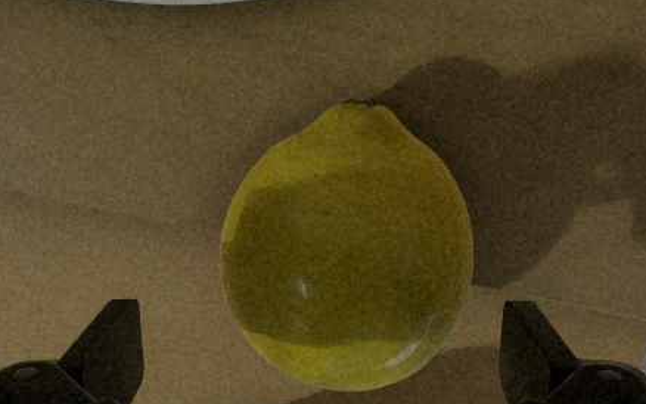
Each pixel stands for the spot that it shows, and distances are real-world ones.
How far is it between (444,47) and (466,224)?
5.9cm

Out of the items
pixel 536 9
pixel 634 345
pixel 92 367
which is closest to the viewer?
pixel 92 367

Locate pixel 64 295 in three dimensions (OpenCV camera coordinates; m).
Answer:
(-0.099, 0.036, 0.261)

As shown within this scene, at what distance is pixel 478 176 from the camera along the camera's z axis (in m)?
0.21

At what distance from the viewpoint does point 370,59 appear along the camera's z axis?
0.20 m

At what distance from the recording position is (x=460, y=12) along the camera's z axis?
7.82 inches

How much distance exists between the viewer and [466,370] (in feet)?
0.88

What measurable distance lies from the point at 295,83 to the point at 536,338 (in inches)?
4.16

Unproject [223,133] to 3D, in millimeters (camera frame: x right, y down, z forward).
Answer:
(-30, -20, 208)

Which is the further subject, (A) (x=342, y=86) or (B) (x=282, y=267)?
(A) (x=342, y=86)

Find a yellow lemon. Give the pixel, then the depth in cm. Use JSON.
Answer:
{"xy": [338, 260], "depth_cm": 15.1}

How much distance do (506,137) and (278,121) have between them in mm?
69

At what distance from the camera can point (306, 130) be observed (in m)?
0.17

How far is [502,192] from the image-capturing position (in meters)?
0.21

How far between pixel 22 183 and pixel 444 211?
13.2cm

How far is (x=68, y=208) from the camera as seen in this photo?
25.3cm

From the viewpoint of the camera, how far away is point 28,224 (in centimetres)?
25.5

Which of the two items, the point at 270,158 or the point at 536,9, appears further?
the point at 536,9
